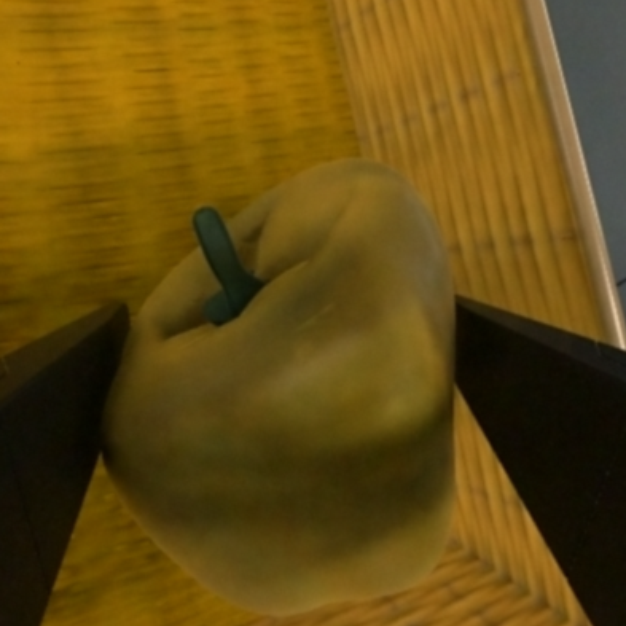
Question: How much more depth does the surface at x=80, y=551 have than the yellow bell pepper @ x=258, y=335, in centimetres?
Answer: 6.7 centimeters more distance.

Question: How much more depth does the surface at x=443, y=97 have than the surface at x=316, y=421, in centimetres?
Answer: 9.2 centimeters more distance.

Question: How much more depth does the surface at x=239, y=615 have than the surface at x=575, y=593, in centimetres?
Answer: 7.6 centimeters more distance.

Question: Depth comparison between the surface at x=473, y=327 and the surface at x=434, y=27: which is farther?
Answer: Probably the surface at x=434, y=27.

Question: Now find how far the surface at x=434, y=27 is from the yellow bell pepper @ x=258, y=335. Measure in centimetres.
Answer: About 14.7 centimeters apart.

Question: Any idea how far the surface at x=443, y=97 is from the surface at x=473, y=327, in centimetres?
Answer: I get 10.3 centimeters.

